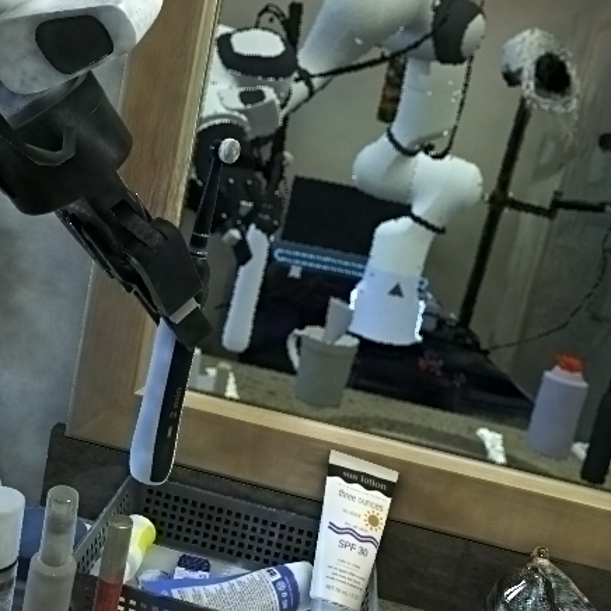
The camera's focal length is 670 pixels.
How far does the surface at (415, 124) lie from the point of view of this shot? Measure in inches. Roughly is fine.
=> About 22 in from the camera.
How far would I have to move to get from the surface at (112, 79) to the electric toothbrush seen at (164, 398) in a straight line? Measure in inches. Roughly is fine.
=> Straight line: 12 in.
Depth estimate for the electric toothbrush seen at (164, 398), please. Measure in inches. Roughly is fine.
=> The depth is 17 in.
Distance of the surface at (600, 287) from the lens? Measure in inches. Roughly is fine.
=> 23 in or so.
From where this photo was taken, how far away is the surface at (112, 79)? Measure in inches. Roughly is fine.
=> About 23 in.
